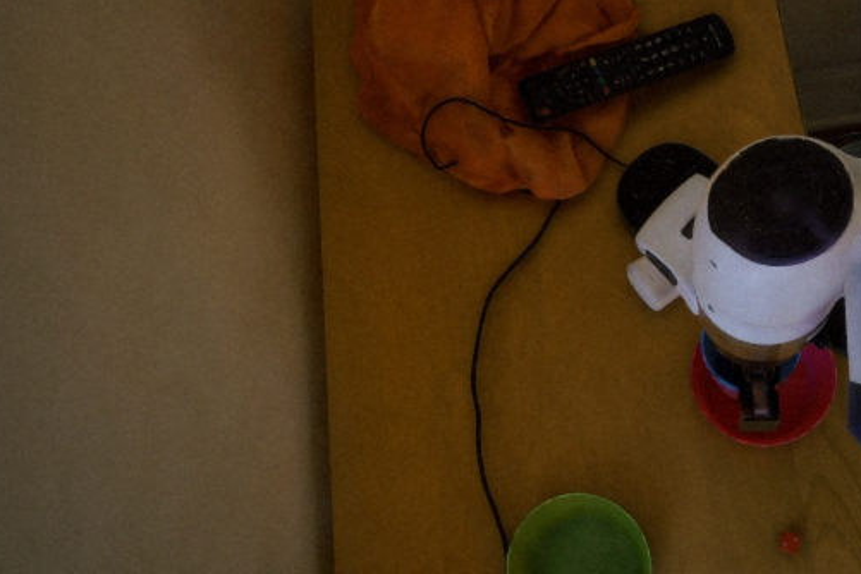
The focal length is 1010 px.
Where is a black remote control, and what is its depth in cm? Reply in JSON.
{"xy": [629, 73], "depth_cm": 96.2}
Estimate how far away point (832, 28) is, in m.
1.497
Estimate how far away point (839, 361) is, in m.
0.886
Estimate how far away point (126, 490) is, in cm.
63.4
